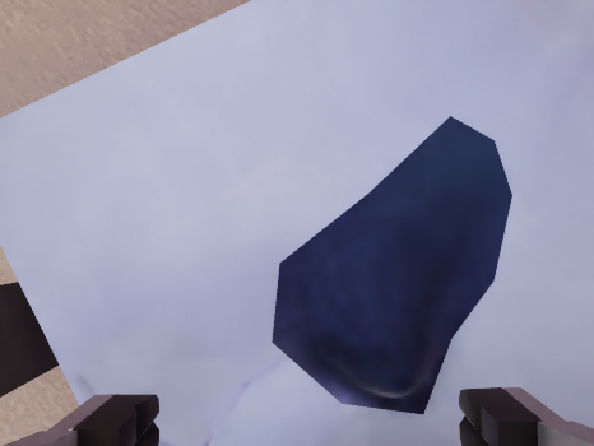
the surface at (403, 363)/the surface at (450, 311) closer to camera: surface at (403, 363)
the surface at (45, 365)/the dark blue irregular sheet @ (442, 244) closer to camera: dark blue irregular sheet @ (442, 244)
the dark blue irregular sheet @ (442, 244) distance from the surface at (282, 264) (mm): 113
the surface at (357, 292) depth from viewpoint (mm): 205
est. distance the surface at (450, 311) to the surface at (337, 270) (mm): 84
